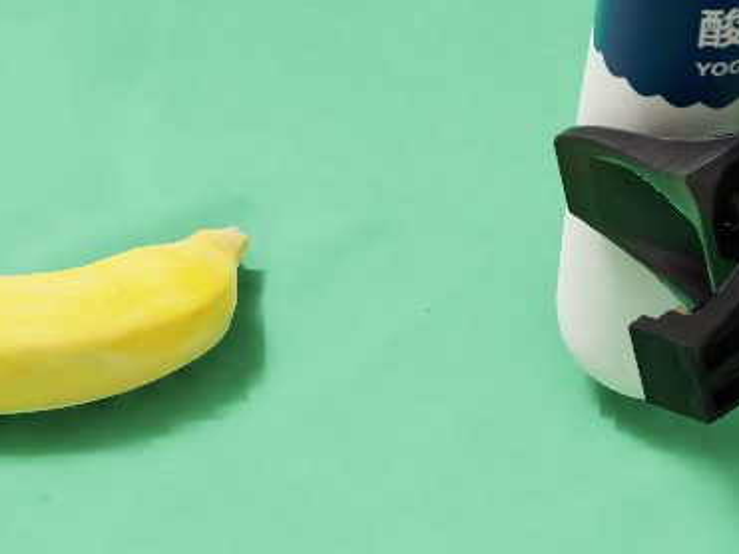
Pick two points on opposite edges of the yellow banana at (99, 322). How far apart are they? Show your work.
Physical size ≈ 3.2 cm
Endpoints: (90, 265), (112, 394)
Apparent size = sqrt((112 - 90)^2 + (394 - 265)^2) = 131 px
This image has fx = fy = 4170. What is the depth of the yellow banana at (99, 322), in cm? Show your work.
Depth = focal length * physical size / apparent size = 4170 * 3.2 / 131 = 101.9 cm
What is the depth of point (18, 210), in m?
1.053
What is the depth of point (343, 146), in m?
1.083
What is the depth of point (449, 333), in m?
1.033
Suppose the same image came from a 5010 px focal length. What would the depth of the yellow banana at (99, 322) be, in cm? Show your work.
Depth = focal length * physical size / apparent size = 5010 * 3.2 / 131 = 122.4 cm
